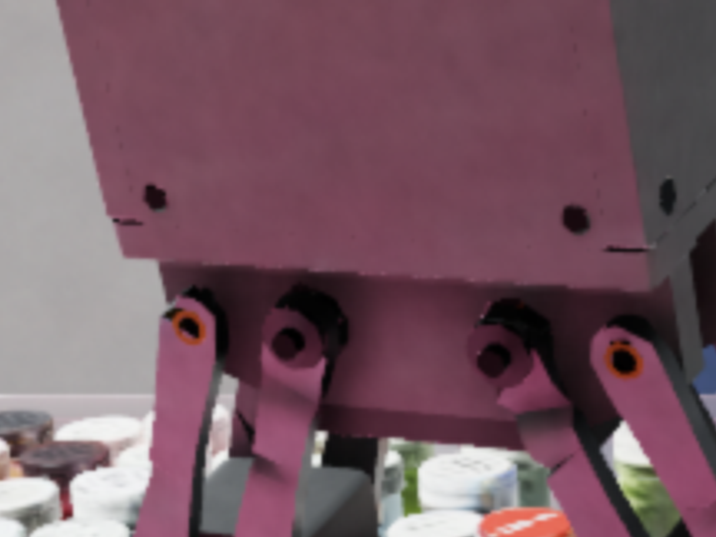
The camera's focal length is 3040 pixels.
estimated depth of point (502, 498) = 594 mm
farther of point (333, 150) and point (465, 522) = Point (465, 522)
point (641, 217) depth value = 412 mm
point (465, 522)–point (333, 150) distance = 154 mm
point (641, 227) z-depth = 413 mm
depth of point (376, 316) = 453 mm
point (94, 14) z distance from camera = 443 mm
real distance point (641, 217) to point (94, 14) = 88 mm
